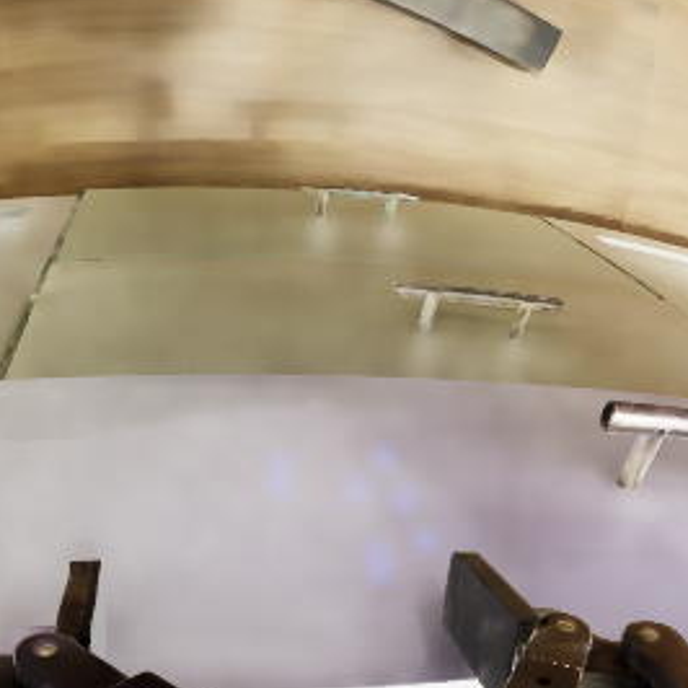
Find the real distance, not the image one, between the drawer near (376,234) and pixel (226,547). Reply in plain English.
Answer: 54 cm or so.
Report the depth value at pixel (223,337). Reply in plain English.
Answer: Around 41 cm.
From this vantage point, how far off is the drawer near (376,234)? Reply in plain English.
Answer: Estimated at 68 cm.
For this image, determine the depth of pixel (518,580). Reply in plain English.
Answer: I'd say 18 cm.
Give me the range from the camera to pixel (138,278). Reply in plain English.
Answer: 49 cm.
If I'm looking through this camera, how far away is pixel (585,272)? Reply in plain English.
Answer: Maybe 70 cm.
